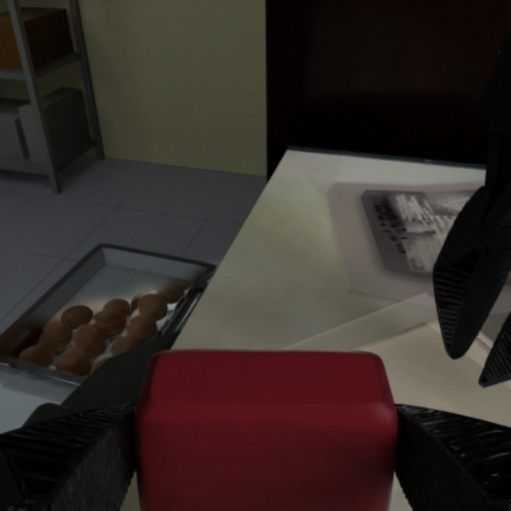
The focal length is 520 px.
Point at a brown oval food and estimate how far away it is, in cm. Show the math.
Location: (52, 338)
Endpoints: (39, 338), (70, 338)
Size in pixels = 70 - 39 = 31 px
Actual size ≈ 8.6 cm
Depth = focal length × actual size / size in pixels = 520 × 8.6 / 31 = 144.3 cm
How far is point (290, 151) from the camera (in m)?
0.570
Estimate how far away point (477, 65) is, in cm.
53.9
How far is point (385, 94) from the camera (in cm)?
58.1
